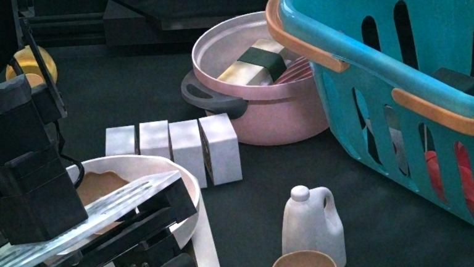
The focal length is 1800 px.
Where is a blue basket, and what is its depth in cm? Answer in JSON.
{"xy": [360, 68], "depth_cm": 116.4}
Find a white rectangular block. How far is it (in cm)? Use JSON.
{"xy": [214, 152], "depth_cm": 127.1}
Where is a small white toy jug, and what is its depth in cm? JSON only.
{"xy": [323, 228], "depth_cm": 115.4}
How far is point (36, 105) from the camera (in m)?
0.936
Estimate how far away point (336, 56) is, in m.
1.184
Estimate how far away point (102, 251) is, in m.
0.941
